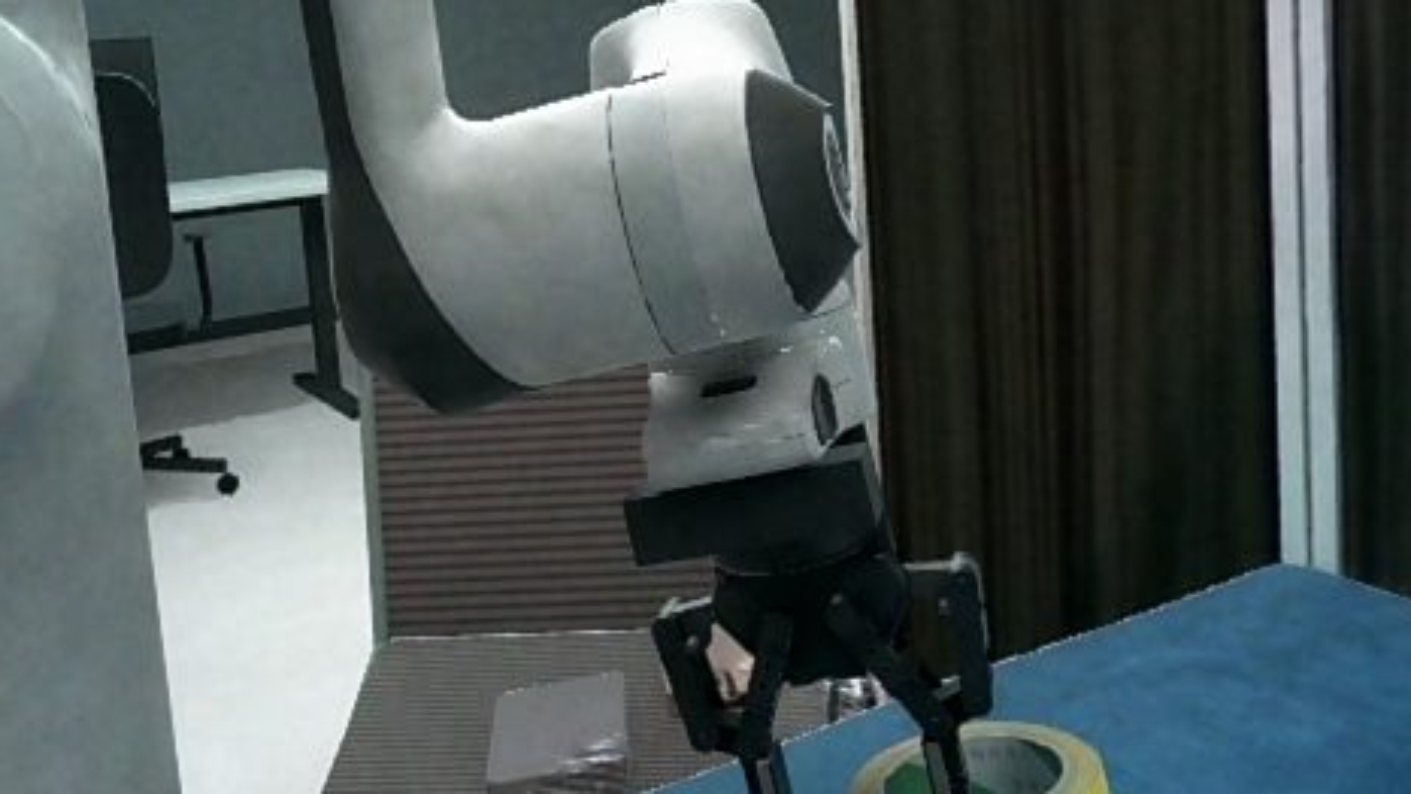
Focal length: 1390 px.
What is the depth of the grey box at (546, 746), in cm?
119.4
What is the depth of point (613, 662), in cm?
142.8
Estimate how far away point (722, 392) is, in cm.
51.5
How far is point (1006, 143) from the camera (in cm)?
124.4
